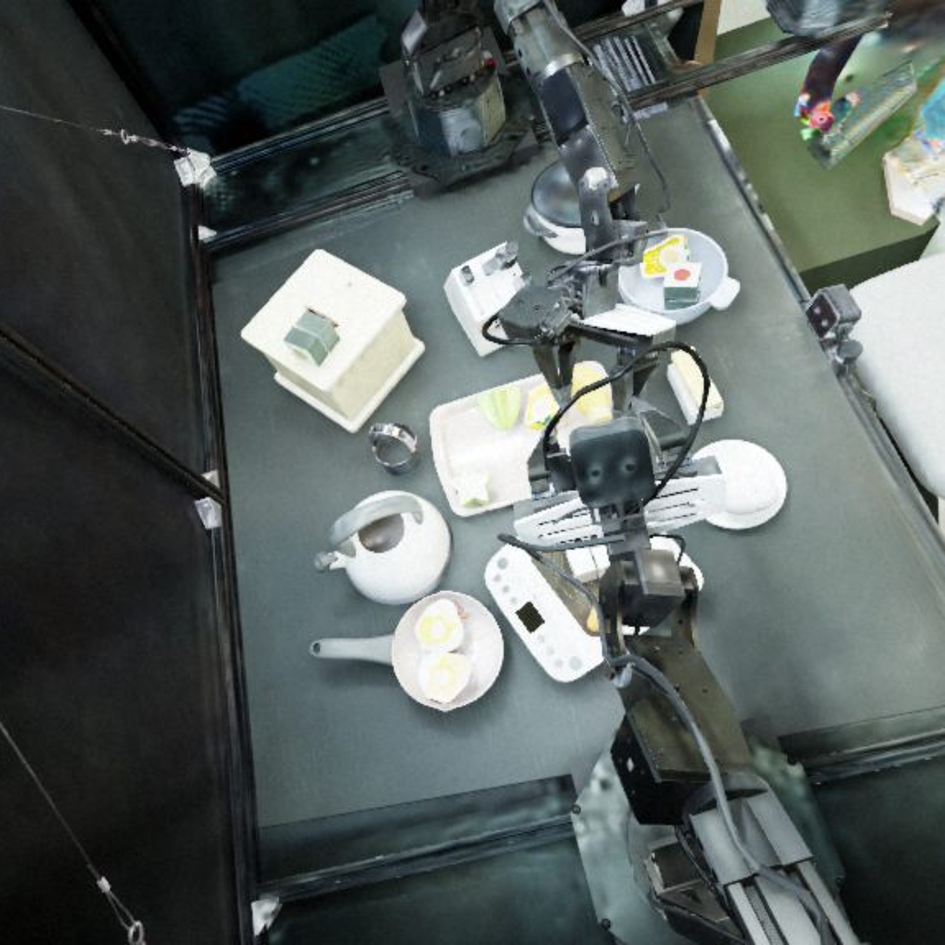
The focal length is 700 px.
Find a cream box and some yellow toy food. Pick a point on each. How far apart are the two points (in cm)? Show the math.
Cream box: pixel (376, 322), depth: about 80.3 cm
Yellow toy food: pixel (658, 256), depth: about 83.8 cm
Gap in the image plane: about 34.7 cm
Depth gap = 83.8 - 80.3 = 3.5 cm
Straight-line distance = sqrt(gap in the image plane^2 + depth gap^2) = sqrt(34.7^2 + 3.5^2) = 34.9 cm
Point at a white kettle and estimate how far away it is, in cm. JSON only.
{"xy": [391, 524], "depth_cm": 81.8}
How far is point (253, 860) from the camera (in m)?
0.692
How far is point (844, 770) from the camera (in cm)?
60.9
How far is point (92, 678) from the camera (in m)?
0.576
